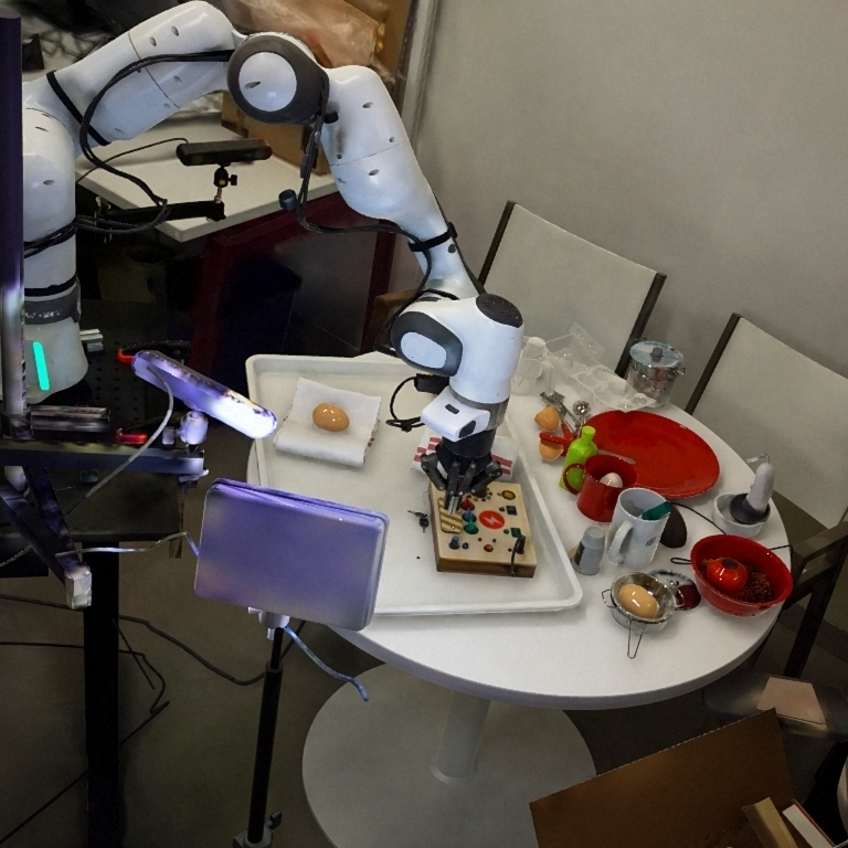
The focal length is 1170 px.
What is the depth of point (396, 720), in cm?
242.2
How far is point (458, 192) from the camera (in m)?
3.023
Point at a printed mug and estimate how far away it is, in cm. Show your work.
Position in the image: (629, 550)
Endpoints: (626, 565), (648, 489)
Size in the image = sqrt((648 - 626)**2 + (565 - 489)**2) = 79 px
Physical size ~ 12.5 cm
Depth = focal length * physical size / size in the image = 1170 * 12.5 / 79 = 185.1 cm
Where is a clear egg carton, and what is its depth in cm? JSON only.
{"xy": [581, 366], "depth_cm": 229.7}
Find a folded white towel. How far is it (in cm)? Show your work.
Position in the image: (354, 444)
Endpoints: (287, 413), (375, 434)
Size in the image = sqrt((375 - 287)**2 + (434 - 413)**2) = 90 px
Physical size ~ 15.1 cm
Depth = focal length * physical size / size in the image = 1170 * 15.1 / 90 = 196.3 cm
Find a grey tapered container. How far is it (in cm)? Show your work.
Position in the image: (592, 549)
Endpoints: (584, 575), (593, 526)
Size in the image = sqrt((593 - 584)**2 + (575 - 526)**2) = 50 px
Physical size ~ 7.8 cm
Depth = focal length * physical size / size in the image = 1170 * 7.8 / 50 = 182.5 cm
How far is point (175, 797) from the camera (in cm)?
218.5
